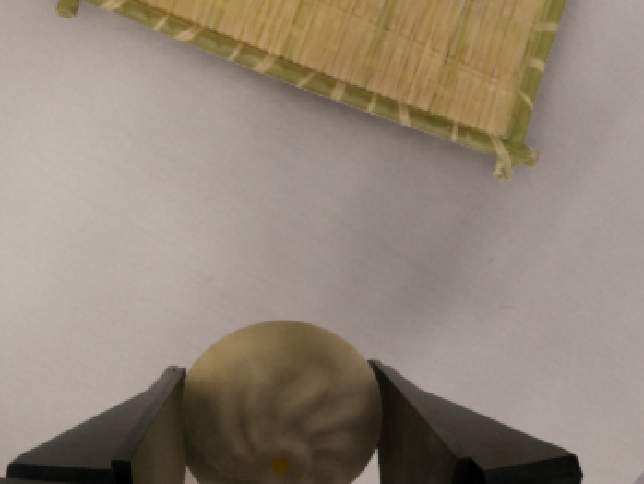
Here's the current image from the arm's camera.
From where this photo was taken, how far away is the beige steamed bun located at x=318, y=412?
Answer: Depth: 0.15 m.
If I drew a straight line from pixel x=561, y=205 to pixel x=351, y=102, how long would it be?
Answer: It comes to 0.14 m.
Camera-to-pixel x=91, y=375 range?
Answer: About 0.28 m from the camera.
